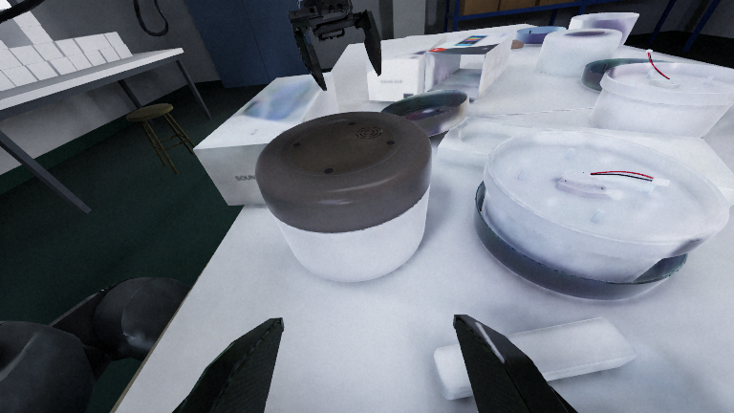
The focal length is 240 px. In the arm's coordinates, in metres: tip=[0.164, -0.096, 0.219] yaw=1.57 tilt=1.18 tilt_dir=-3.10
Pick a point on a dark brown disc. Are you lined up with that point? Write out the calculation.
Dark brown disc: pixel (333, 174)
Going straight down, the gripper lands at: (387, 401)
Error right in the picture ≈ -0.031 m
Error up in the picture ≈ 0.127 m
Picture right, in the arm's axes = (cos(yaw), sin(yaw)) = (cos(1.57), sin(1.57)) = (0.001, 1.000)
Picture up, in the arm's axes = (-sin(yaw), cos(yaw)) = (-1.000, 0.001)
Move = error right × picture right + error up × picture up = -0.031 × (0.001, 1.000) + 0.127 × (-1.000, 0.001) = (-0.127, -0.031) m
New position = tip + move = (0.164, -0.096) + (-0.127, -0.031) = (0.037, -0.127) m
Length of the move = √((-0.127)² + (-0.031)²) = 0.131 m
Lined up (within 0.02 m)? 0.131 ≥ 0.02, so no
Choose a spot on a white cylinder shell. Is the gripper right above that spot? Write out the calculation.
White cylinder shell: pixel (401, 240)
Going straight down, the gripper lands at: (387, 401)
Error right in the picture ≈ 0.022 m
Error up in the picture ≈ 0.110 m
Picture right, in the arm's axes = (cos(yaw), sin(yaw)) = (cos(1.57), sin(1.57)) = (0.001, 1.000)
Picture up, in the arm's axes = (-sin(yaw), cos(yaw)) = (-1.000, 0.001)
Move = error right × picture right + error up × picture up = 0.022 × (0.001, 1.000) + 0.110 × (-1.000, 0.001) = (-0.110, 0.022) m
New position = tip + move = (0.164, -0.096) + (-0.110, 0.022) = (0.054, -0.074) m
Length of the move = √((-0.110)² + 0.022²) = 0.112 m
Lined up (within 0.02 m)? 0.112 ≥ 0.02, so no
